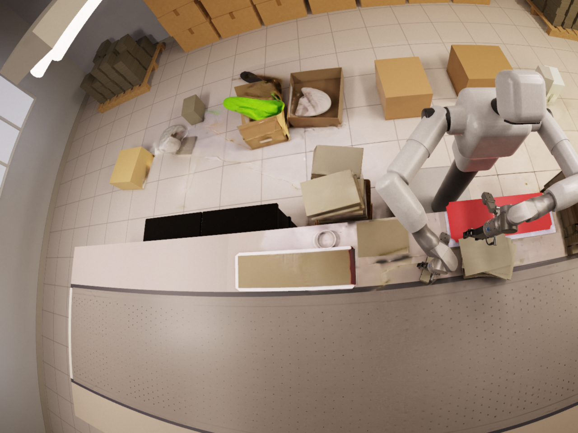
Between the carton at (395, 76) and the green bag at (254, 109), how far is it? 1.18 meters
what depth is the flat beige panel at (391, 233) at 1.20 meters
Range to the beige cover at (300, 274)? 1.26 meters
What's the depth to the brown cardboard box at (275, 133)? 2.37 meters
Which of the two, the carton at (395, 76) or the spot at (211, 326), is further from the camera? the carton at (395, 76)
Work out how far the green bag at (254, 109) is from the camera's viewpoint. 2.21 meters
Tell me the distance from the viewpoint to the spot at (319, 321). 1.18 meters
